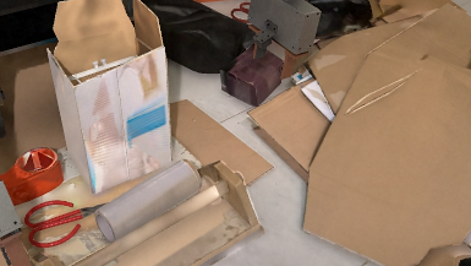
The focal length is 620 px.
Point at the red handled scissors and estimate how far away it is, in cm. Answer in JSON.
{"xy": [33, 232], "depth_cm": 123.6}
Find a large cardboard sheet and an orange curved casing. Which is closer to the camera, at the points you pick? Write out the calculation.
Large cardboard sheet: pixel (470, 79), depth ≈ 152.2 cm
Orange curved casing: pixel (27, 183), depth ≈ 127.4 cm
Comparison: 127.4 < 152.2
Closer: orange curved casing
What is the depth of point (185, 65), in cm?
171.7
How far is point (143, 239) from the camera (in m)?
1.20
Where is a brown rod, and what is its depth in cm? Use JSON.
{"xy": [136, 235], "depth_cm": 119.0}
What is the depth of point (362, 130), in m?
1.45
